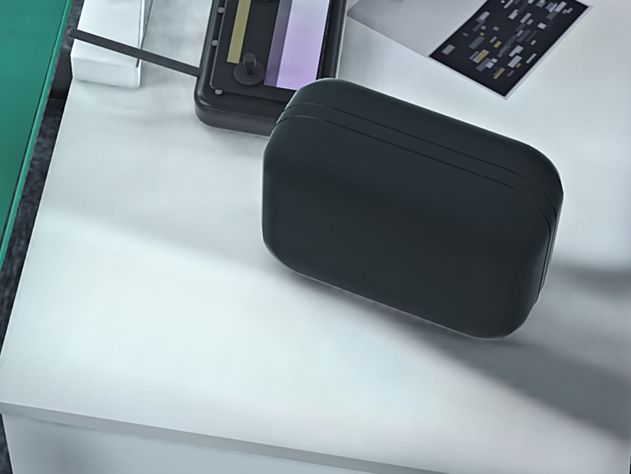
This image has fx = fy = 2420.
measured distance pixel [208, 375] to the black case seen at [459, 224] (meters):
0.31
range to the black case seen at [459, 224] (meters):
2.20
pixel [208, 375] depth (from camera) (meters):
2.33
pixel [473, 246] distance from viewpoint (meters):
2.21
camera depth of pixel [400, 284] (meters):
2.31
